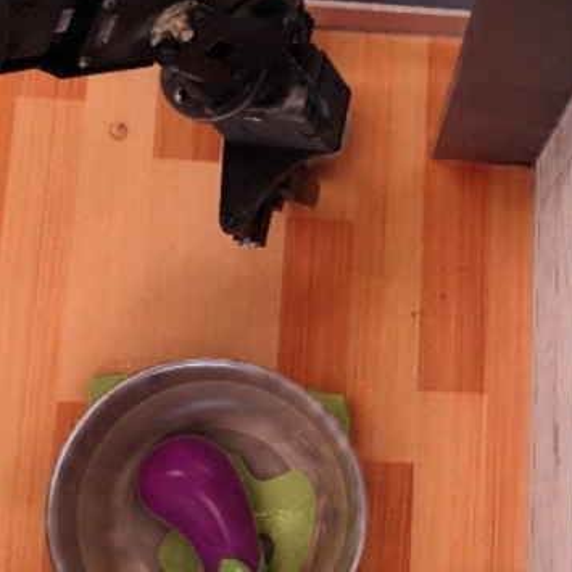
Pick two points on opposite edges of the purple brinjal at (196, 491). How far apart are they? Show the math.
Physical size ≈ 6.5 cm
Edge pixels: (154, 446), (264, 565)
Apparent size = √((264 - 154)² + (565 - 446)²) = 162 px
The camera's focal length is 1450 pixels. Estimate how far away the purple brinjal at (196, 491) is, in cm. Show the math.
Depth = focal length · physical size / apparent size = 1450 · 6.5 / 162 = 58.2 cm
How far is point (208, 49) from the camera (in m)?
0.490
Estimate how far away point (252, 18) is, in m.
0.487
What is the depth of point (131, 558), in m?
0.589
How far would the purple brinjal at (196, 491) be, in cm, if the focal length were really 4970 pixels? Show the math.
Depth = focal length · physical size / apparent size = 4970 · 6.5 / 162 = 199.4 cm
